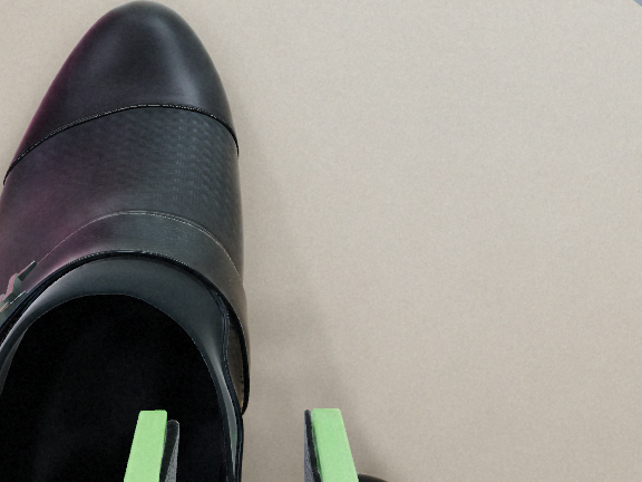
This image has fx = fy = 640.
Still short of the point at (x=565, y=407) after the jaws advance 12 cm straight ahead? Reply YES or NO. NO.
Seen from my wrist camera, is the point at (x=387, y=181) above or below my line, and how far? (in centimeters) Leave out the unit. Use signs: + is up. 3.0
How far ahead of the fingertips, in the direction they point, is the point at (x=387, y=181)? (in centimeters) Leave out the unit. 14.7
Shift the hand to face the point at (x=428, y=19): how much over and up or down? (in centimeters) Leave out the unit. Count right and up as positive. [9.7, 9.8]
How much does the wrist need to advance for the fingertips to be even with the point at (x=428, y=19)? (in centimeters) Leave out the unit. 20.8
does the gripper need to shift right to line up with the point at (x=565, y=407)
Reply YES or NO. YES.
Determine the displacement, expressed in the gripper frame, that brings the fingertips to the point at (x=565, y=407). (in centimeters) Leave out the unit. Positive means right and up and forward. [13.3, -5.0, 8.8]
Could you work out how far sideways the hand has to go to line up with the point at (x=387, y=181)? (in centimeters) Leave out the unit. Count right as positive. 6.8
